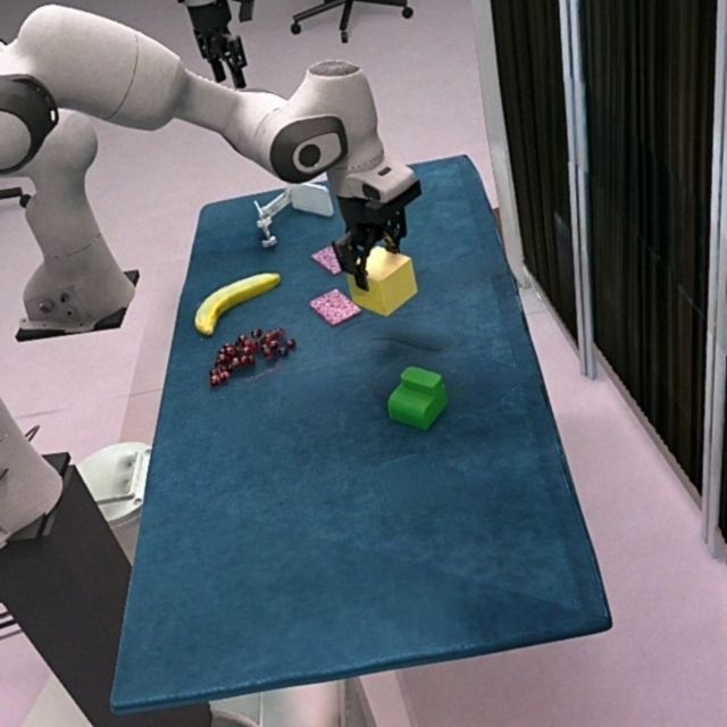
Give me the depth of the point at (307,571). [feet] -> The camera is 3.9 ft from the point at (307,571).
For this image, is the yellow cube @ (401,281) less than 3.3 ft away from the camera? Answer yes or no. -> No.
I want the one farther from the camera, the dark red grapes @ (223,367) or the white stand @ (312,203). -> The white stand is more distant.
